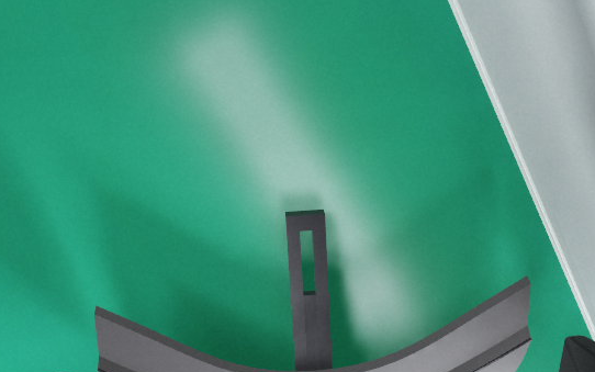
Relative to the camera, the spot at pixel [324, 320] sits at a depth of 115 millimetres.
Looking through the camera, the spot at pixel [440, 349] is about 105 millimetres away.
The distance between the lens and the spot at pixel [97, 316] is 98 millimetres.
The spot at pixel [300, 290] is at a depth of 113 millimetres.
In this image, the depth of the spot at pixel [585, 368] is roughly 99 millimetres.
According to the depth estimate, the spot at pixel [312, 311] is 115 millimetres from the camera.
